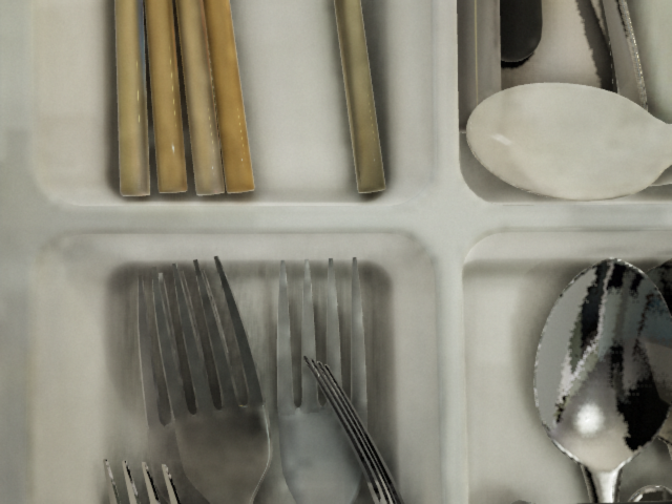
- Tell me if the chopstick at pixel x=134, y=40 is nearer to the camera than 20 inches.
A: Yes B: No
- A
- What's the depth to the fork at pixel x=338, y=477?
A: 7.4 inches B: 15.8 inches C: 3.5 inches
- A
- Work out how far the plastic spoon at pixel x=591, y=163 is from the camera's viewpoint.
A: 14.6 inches B: 6.7 inches
- B
- How far back from the lens is point x=371, y=340?
A: 7.6 inches B: 22.2 inches C: 13.0 inches
- A
